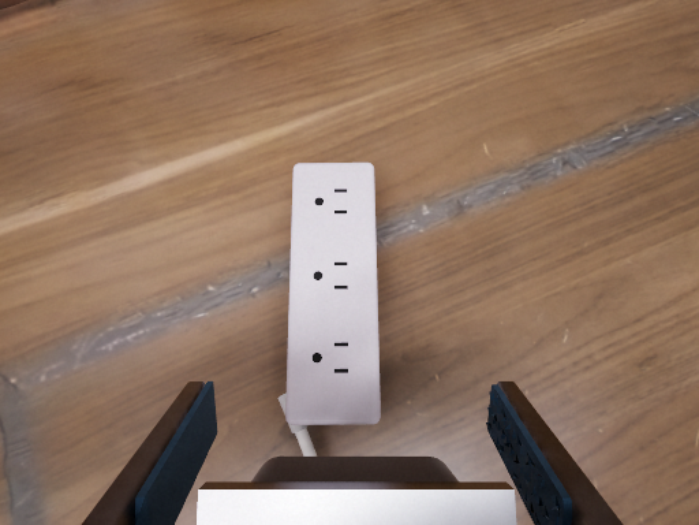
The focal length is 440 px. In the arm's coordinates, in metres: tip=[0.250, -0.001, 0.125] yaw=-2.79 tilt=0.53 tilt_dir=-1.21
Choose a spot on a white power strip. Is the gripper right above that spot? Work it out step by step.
White power strip: pixel (350, 316)
Going straight down, the gripper lands at: (351, 402)
Offset right in the picture: about -0.001 m
Offset up in the picture: about 0.042 m
Picture right, in the arm's axes = (cos(yaw), sin(yaw)) = (cos(-2.79), sin(-2.79)) = (-0.939, -0.344)
Picture up, in the arm's axes = (-sin(yaw), cos(yaw)) = (0.344, -0.939)
Move = offset right * picture right + offset up * picture up = -0.001 * (-0.939, -0.344) + 0.042 * (0.344, -0.939) = (0.015, -0.039) m
Target = tip + move = (0.250, -0.001) + (0.015, -0.039) = (0.265, -0.040) m
Length of the move = sqrt(0.015^2 + (-0.039)^2) = 0.042 m
Lined up (within 0.02 m)? 0.042 >= 0.02, so no
